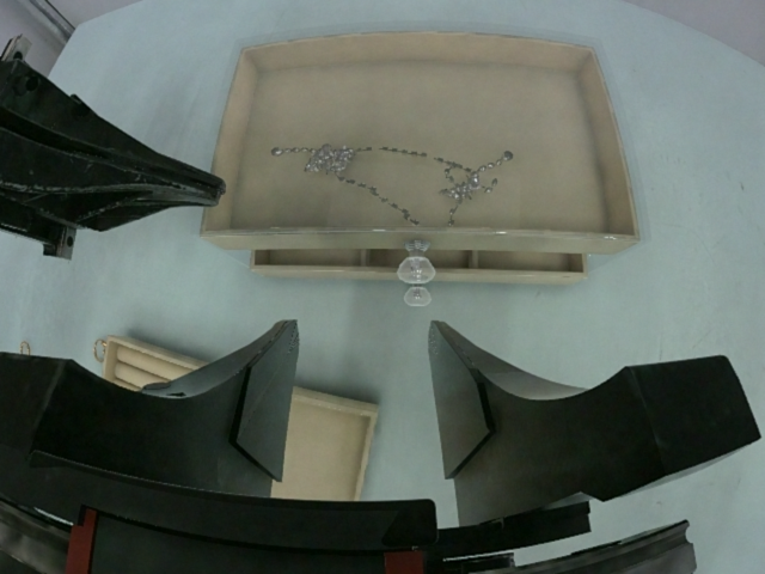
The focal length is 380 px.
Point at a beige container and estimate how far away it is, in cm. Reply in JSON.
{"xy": [409, 270], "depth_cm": 17.6}
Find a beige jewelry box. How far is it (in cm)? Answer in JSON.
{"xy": [396, 160], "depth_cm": 17.3}
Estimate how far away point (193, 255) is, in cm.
28.8
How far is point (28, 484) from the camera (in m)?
0.021
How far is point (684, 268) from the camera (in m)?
0.251
